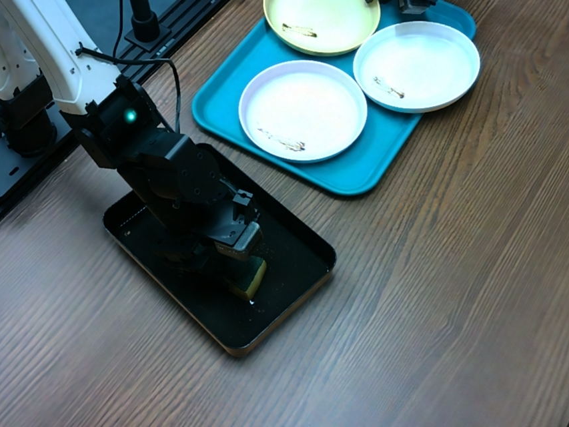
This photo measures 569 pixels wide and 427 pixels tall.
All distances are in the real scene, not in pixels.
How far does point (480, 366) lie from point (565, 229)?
9.27 inches

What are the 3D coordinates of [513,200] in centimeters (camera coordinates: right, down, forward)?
(31.4, -1.8, 103.2)

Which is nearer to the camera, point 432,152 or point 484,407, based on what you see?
point 484,407

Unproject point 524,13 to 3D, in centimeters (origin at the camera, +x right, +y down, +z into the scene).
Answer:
(38.8, -32.2, 121.9)

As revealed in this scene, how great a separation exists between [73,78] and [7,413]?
1.337ft

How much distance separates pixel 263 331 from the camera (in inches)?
34.90

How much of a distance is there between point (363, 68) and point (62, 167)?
18.49 inches

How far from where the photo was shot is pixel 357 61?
1.147 metres

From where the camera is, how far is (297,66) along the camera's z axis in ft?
3.740

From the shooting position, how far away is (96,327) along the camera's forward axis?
94.1 cm

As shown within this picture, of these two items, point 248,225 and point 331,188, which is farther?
point 331,188

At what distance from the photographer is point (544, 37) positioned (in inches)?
46.90

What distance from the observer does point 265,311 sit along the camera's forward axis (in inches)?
37.04

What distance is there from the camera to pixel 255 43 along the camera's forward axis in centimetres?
118.2

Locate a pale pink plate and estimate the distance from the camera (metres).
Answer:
(323, 113), 1.107 metres

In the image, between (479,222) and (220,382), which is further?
(479,222)

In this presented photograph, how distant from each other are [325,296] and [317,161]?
0.203m

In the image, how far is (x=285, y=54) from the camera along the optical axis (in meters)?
1.174
